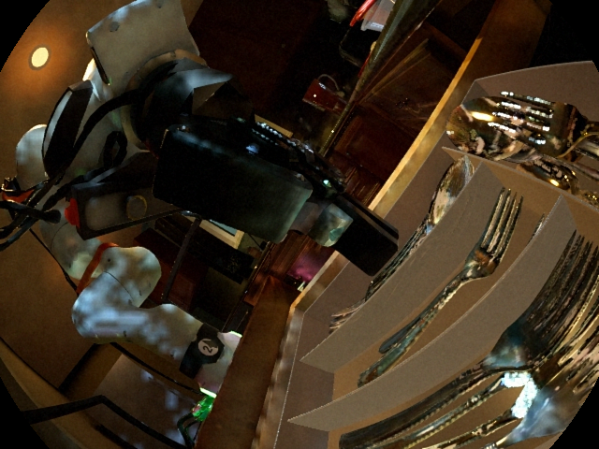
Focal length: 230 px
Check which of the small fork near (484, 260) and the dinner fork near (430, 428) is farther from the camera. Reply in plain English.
For the small fork near (484, 260) versus the dinner fork near (430, 428), the deeper object is the small fork.

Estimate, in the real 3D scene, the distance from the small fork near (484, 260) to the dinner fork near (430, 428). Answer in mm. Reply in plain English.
The small fork near (484, 260) and the dinner fork near (430, 428) are 108 mm apart.

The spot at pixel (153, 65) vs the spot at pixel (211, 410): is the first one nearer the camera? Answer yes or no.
Yes

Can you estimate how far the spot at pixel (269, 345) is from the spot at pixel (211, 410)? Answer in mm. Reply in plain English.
The actual distance between the spot at pixel (211, 410) and the spot at pixel (269, 345) is close to 104 mm.

